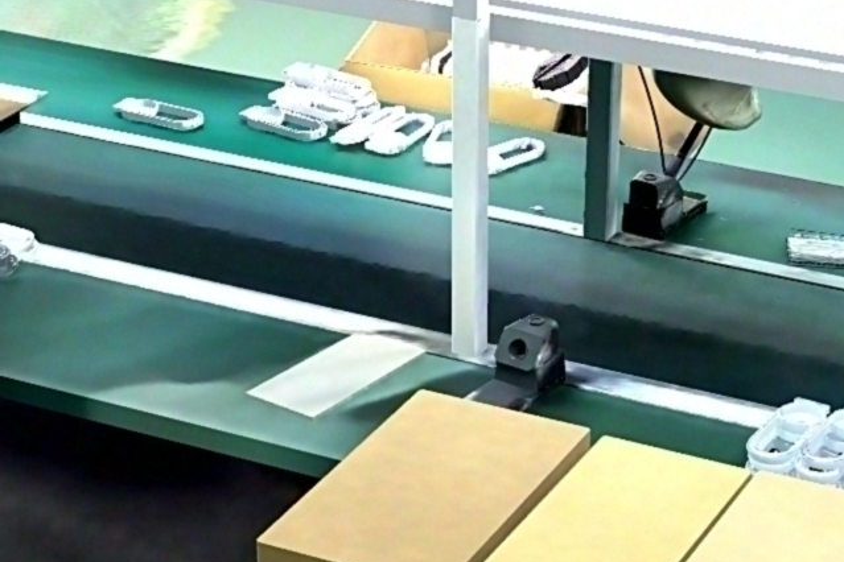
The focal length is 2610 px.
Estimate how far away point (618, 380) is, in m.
3.653
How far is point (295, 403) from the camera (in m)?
3.579
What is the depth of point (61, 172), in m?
4.329
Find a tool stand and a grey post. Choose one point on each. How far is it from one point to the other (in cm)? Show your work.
Tool stand: at (675, 205), depth ≈ 410.6 cm
Grey post: at (600, 77), depth ≈ 399.1 cm
Offset in the image plane ≈ 23.1 cm
Depth offset = 410.6 − 399.1 = 11.5 cm
Distance = √(offset in the image plane² + depth offset²) = √(23.1² + 11.5²) = 25.8 cm
